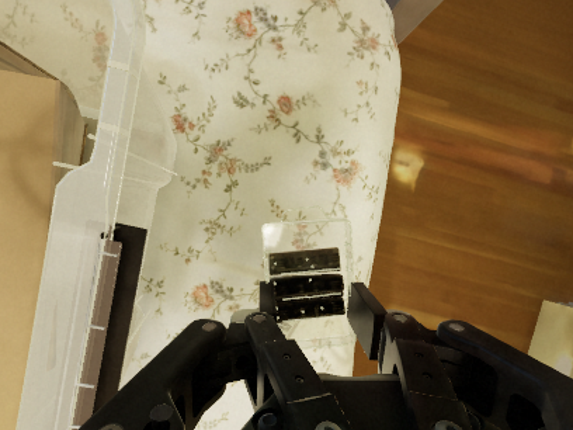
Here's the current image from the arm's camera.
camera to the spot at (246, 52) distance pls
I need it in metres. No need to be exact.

0.40

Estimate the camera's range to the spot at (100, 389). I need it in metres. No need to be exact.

0.17

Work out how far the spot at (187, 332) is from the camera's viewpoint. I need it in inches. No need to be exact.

4

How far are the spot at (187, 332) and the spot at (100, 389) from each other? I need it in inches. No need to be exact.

4

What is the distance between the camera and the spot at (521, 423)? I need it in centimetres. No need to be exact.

10

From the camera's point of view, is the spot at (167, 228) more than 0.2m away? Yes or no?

yes

